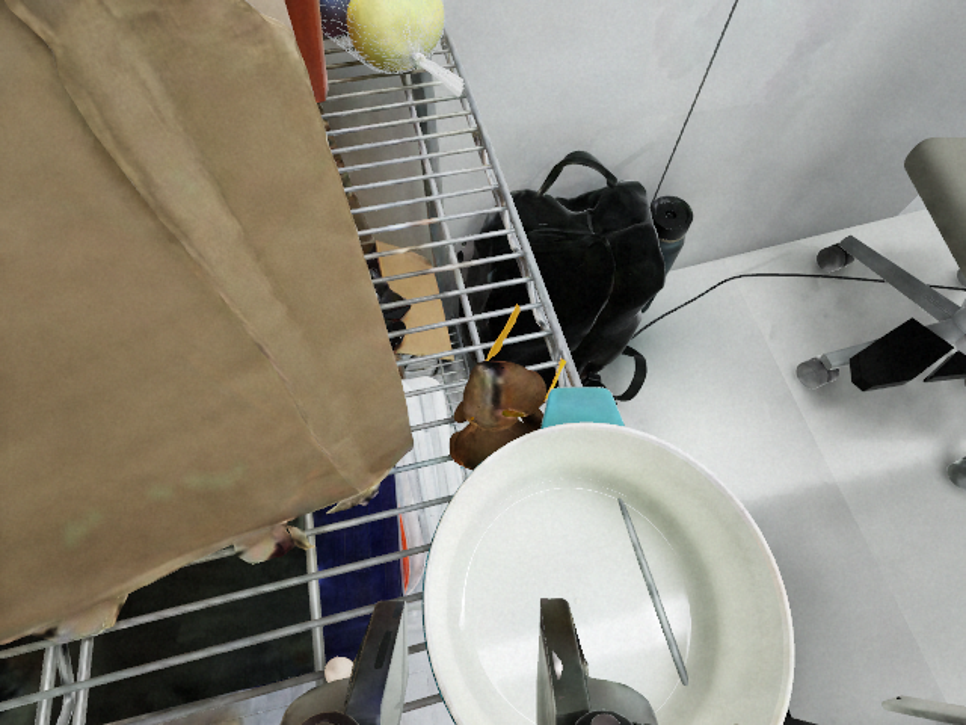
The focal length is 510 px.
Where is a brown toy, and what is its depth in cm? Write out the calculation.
Location: (504, 404)
Opposite edges: (469, 377), (541, 406)
Apparent span = √((541 - 469)² + (406 - 377)²) = 78 px
Physical span ≈ 3.8 cm
Distance = focal length · physical span / apparent span = 510 · 3.8 / 78 = 24.8 cm
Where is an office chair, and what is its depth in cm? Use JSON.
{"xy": [901, 364], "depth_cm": 94.5}
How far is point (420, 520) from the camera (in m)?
0.640
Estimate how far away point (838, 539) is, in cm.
94.3
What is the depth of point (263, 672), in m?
0.509
